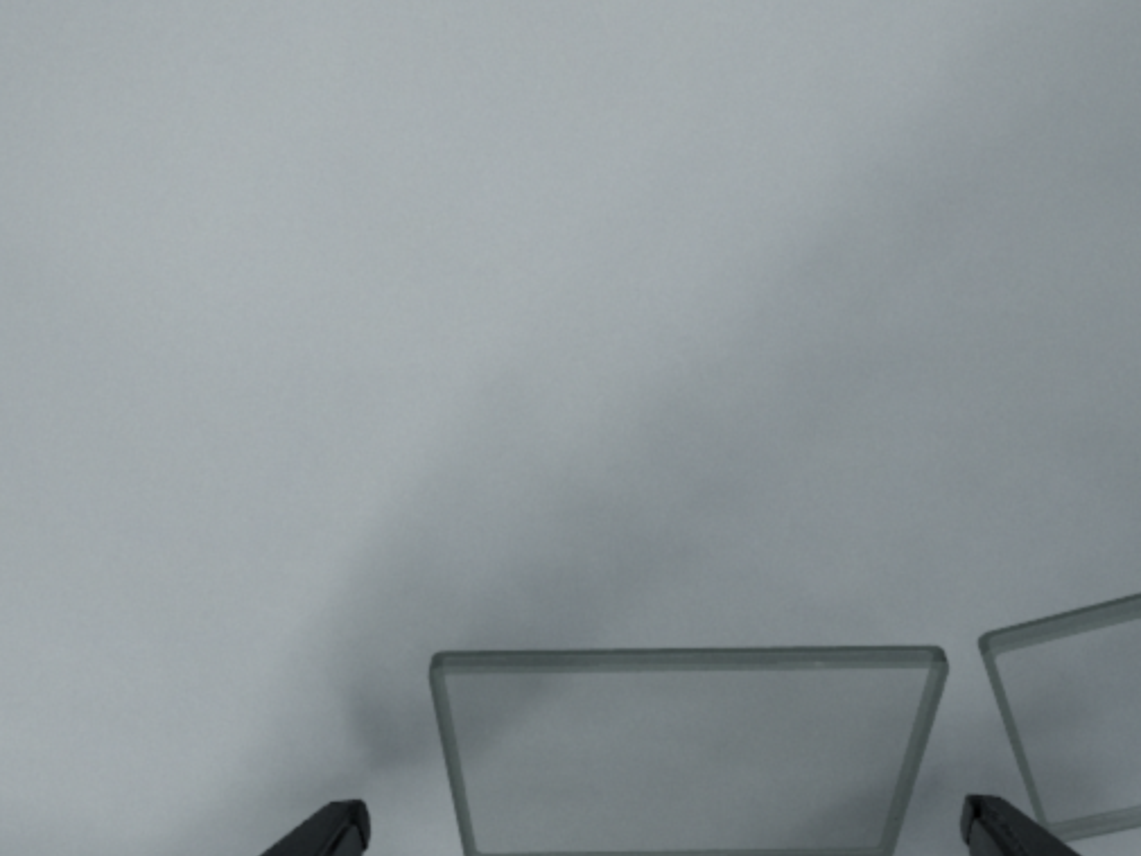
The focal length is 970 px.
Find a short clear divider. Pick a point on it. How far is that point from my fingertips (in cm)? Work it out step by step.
Where the fingertips would meet: pixel (662, 812), depth ≈ 10.2 cm
Short clear divider: pixel (834, 714), depth ≈ 9.9 cm
Ahead = object depth − fingertip depth = 9.9 − 10.2 = -0.3 cm
Right of the fingertips ≈ 1.8 cm
Down from the fingertips ≈ -1.1 cm
Distance = √(ahead² + right² + down²) = √((-0.3)² + 1.8² + (-1.1)²) = 2.1 cm
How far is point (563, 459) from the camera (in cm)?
8.1
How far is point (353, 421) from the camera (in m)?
0.08
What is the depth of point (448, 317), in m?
0.07
